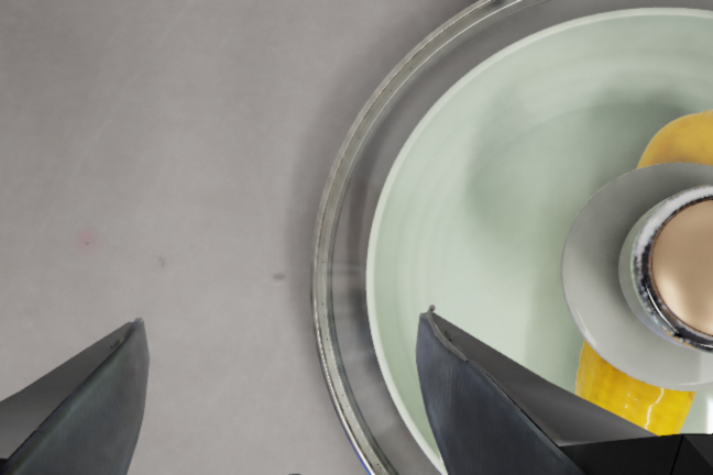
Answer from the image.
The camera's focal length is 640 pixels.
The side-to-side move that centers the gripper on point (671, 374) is 115 millimeters to the right.
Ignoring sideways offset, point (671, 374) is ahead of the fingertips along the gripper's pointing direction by 37 millimeters.
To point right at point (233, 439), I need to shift 19 millimeters to the left and 105 millimeters down.
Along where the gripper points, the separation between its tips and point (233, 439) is 92 millimeters.
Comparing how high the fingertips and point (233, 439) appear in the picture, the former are higher.
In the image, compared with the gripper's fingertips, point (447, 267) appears higher.
